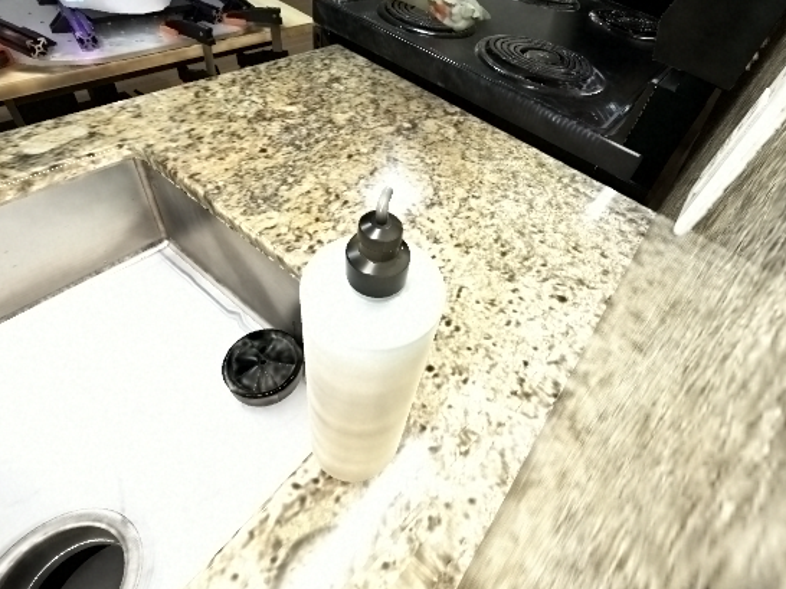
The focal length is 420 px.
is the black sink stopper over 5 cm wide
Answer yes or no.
Yes
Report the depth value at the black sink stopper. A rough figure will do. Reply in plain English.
The range from the camera to the black sink stopper is 45 cm.
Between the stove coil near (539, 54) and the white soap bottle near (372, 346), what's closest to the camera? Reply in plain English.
In this photo, of the stove coil near (539, 54) and the white soap bottle near (372, 346), the one closer to the camera is the white soap bottle.
